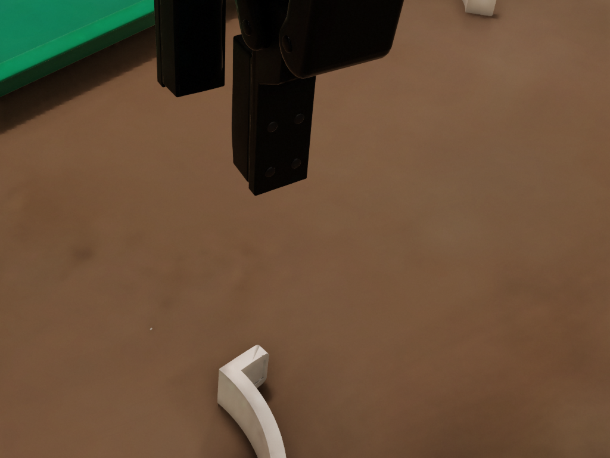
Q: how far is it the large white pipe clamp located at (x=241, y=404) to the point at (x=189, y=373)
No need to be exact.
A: Roughly 0.04 m
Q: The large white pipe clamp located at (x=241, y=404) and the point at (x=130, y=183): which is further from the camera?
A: The point at (x=130, y=183)
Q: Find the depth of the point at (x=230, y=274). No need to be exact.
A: Roughly 0.50 m
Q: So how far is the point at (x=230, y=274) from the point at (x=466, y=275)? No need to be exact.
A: Roughly 0.13 m
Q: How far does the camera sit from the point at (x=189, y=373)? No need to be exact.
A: Roughly 0.45 m
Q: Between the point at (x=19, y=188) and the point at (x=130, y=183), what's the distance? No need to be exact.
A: Roughly 0.06 m
